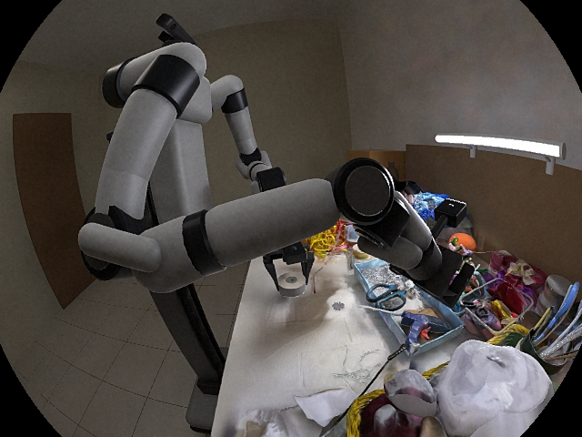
Operator: For this image, is the ribbon spool @ x=293, y=286 less than 1000 mm away from the camera? (Y/N)
Robot: Y
Operator: how far between the surface at x=209, y=206 and the blue glue gun @ x=444, y=327
(in mm) Digits only.
Robot: 617
Operator: Along the viewing direction, how far away is the surface at x=101, y=178 (mm)? Digits only.
Robot: 183
Operator: the depth at the blue glue gun @ x=444, y=327 (mm)? Digits only.
Robot: 320
